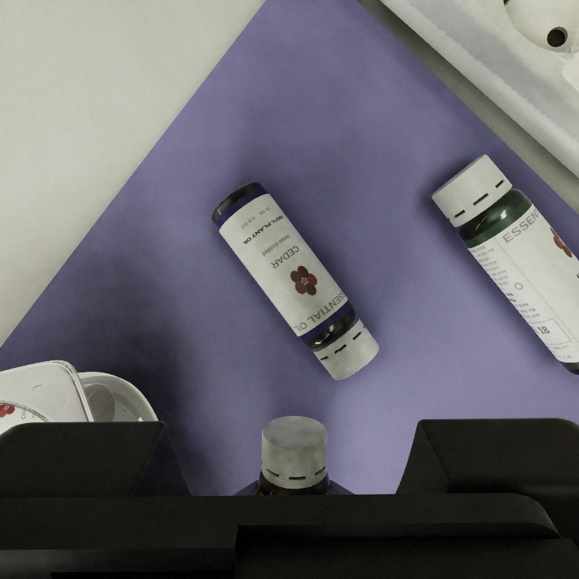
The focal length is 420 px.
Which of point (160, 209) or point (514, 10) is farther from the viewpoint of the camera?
point (160, 209)

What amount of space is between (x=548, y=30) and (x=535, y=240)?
6.0 centimetres

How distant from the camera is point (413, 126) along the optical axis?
15.4 cm

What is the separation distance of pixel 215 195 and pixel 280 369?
7.8 centimetres

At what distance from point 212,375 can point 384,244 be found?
9.4cm

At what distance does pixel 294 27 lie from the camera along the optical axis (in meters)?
0.157

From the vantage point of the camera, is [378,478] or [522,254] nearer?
[522,254]

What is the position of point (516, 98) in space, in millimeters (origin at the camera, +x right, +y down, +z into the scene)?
(70, -59, 131)

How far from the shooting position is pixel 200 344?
0.187 m

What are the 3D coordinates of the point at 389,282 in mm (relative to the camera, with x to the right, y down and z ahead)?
(39, -3, 165)

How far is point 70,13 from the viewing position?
17.6 centimetres

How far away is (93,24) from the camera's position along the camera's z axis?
0.175m

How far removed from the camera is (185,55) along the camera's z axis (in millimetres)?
169

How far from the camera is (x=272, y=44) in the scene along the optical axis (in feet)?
0.524

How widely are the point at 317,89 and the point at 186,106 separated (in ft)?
0.174

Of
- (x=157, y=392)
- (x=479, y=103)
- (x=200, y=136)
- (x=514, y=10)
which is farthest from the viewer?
(x=157, y=392)

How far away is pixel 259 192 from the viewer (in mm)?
153
